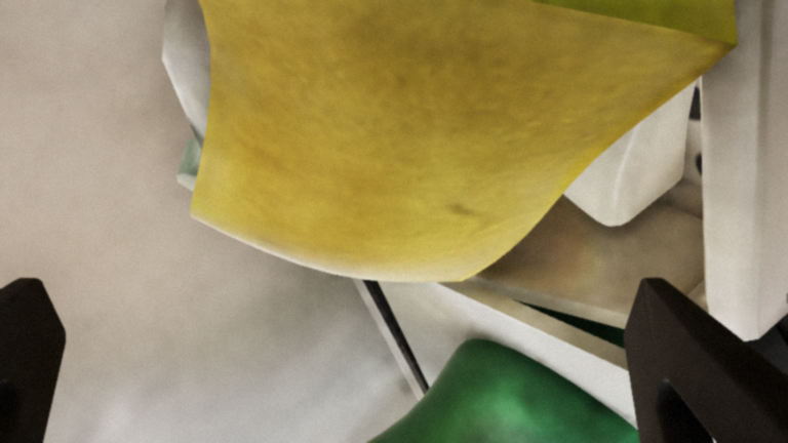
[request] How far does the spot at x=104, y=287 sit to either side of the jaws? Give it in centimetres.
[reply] left by 7.3
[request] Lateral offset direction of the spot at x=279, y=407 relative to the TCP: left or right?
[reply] left
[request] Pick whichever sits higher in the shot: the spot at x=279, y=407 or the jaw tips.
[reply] the jaw tips
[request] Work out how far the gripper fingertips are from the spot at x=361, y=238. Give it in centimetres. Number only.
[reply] 3.0
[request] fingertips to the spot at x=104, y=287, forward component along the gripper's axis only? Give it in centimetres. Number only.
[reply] 6.1
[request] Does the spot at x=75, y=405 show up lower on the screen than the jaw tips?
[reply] yes
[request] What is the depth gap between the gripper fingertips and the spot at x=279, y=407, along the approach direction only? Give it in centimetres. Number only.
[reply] 7.3
